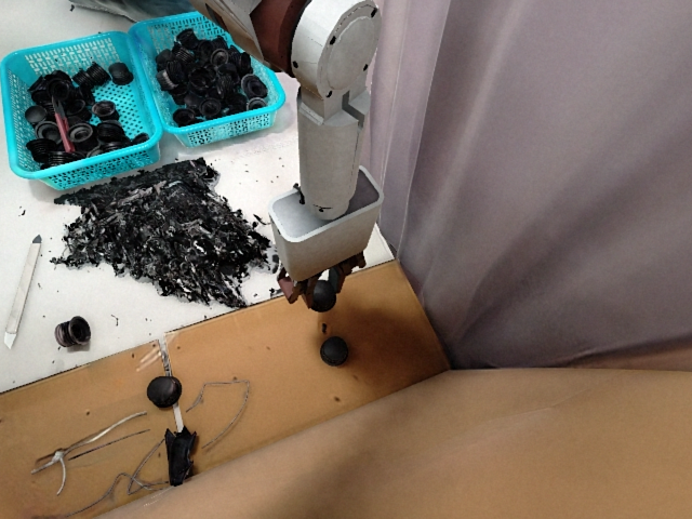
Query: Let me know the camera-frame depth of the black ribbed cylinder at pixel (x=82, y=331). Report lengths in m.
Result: That's 0.496 m.
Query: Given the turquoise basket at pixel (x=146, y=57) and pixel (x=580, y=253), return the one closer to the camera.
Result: Pixel (x=580, y=253) is nearer the lens.
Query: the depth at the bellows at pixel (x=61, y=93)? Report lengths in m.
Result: It's 0.635 m away.
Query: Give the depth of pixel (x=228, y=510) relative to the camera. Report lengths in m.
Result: I'd say 0.261 m.
